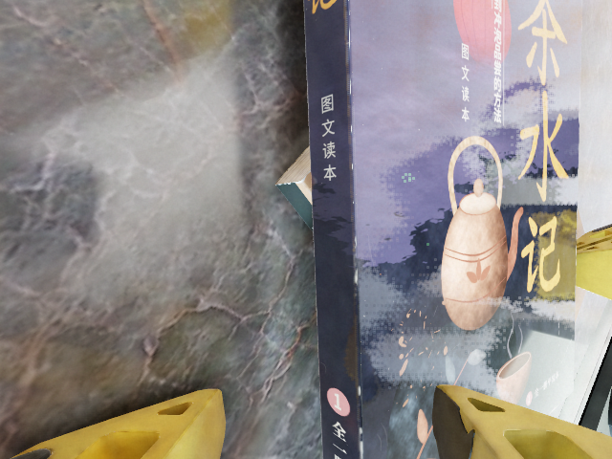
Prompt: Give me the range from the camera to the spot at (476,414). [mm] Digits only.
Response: 70

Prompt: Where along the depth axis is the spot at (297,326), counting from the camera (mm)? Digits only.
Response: 110

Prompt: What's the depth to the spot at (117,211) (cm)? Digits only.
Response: 7.8

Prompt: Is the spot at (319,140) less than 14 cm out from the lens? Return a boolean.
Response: true

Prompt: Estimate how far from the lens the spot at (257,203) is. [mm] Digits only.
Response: 100

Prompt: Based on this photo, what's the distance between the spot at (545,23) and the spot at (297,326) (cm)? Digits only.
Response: 15.0

